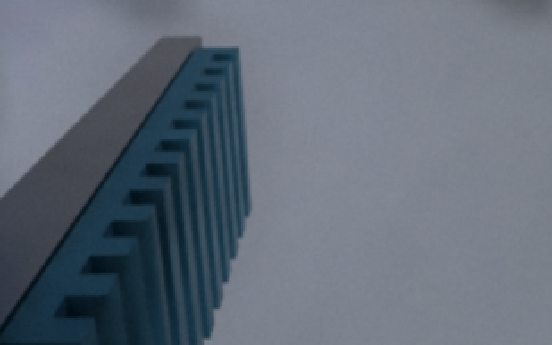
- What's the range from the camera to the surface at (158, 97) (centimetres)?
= 7.3
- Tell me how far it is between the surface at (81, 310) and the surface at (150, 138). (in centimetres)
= 2.1
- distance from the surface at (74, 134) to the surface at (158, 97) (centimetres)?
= 0.8
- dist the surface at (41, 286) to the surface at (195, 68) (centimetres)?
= 3.5
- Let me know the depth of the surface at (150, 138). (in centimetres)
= 6.6
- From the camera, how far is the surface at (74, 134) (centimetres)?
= 6.7
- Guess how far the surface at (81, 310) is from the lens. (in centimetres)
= 4.8
